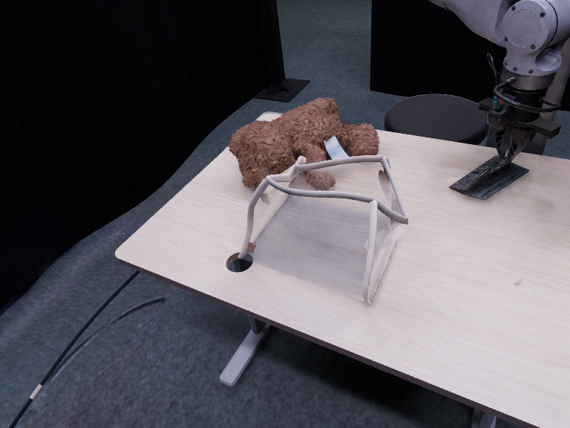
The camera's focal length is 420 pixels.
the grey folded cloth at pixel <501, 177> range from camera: 84 centimetres
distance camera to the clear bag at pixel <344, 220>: 57 centimetres
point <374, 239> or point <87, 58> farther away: Point <87, 58>
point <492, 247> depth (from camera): 72 centimetres
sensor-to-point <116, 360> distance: 134 centimetres
